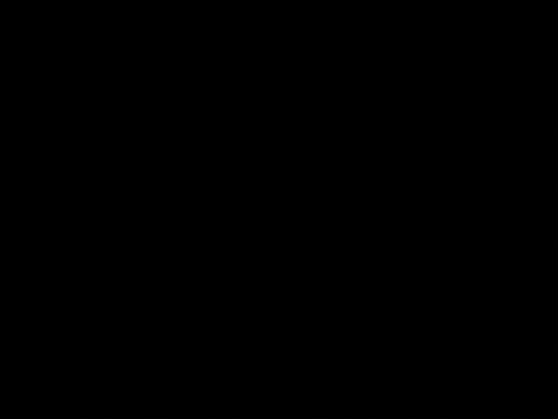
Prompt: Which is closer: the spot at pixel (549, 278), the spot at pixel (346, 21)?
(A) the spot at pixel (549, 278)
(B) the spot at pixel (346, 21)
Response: B

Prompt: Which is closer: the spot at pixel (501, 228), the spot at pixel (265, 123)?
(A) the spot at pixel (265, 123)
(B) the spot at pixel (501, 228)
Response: A

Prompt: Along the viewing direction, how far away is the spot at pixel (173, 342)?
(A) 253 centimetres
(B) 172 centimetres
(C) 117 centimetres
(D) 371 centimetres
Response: C

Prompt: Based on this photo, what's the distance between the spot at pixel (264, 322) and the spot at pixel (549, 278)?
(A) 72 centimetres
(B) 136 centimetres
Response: A

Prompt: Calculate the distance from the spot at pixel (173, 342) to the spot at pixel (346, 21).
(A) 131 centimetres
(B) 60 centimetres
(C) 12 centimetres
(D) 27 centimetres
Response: B

